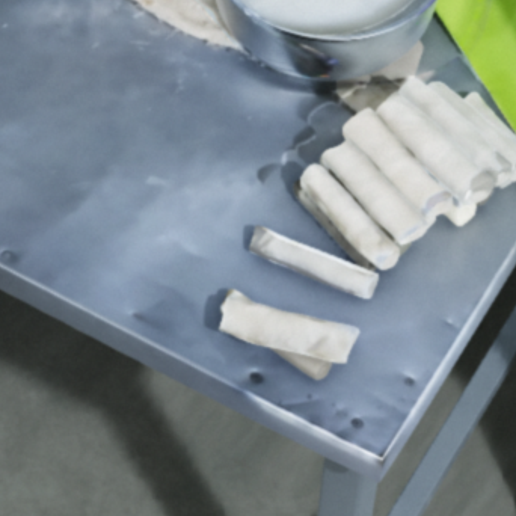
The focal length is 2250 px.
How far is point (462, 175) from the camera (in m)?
1.673
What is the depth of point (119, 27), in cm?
180.9
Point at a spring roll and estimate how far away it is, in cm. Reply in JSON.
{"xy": [385, 153], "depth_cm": 168.5}
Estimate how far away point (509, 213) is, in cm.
173.4
